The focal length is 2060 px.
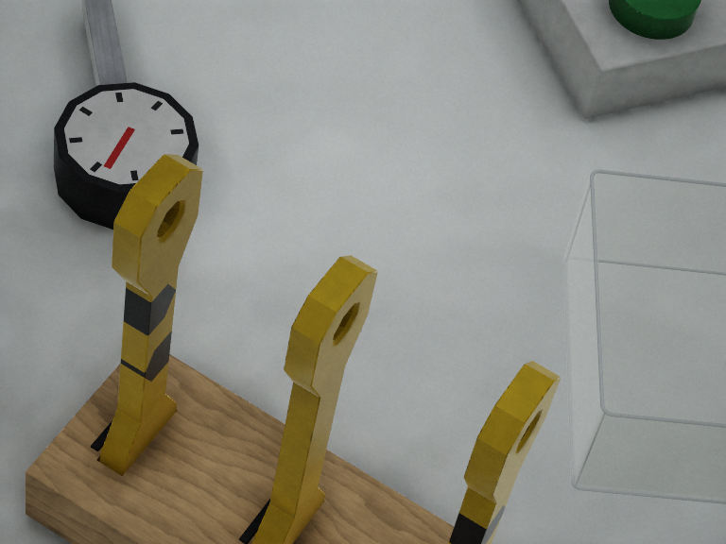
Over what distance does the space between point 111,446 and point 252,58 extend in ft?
0.601

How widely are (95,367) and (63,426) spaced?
23 millimetres

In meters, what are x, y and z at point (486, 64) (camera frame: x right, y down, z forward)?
(0.043, -0.072, 0.713)

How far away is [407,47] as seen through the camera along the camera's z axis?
0.712 m

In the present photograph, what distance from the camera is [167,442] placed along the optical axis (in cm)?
57.8

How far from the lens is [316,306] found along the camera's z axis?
1.545 ft

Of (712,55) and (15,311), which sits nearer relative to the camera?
(15,311)

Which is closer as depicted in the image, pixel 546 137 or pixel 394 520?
pixel 394 520

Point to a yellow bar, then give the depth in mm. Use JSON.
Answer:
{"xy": [504, 457], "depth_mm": 461}

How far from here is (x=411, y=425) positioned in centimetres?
62.2

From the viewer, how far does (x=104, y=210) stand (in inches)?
25.29

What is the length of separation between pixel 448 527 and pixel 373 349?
80mm

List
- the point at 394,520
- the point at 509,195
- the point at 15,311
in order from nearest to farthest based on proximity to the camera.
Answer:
the point at 394,520, the point at 15,311, the point at 509,195

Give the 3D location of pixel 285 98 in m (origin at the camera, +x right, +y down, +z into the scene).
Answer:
(-0.026, -0.058, 0.691)

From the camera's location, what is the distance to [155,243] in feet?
1.618

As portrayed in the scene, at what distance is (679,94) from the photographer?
712 millimetres

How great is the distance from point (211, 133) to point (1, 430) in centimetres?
13.2

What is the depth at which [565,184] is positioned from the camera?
686 millimetres
